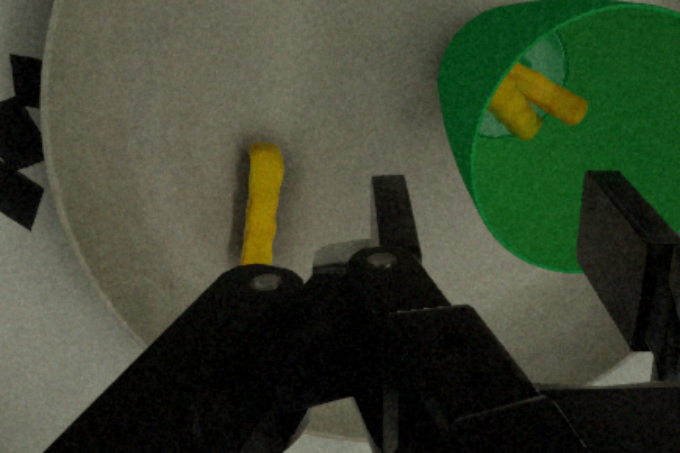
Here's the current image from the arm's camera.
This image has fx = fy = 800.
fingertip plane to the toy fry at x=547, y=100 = 0.108 meters
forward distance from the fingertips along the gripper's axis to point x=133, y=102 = 0.107 meters
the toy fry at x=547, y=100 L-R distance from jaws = right 0.040 meters
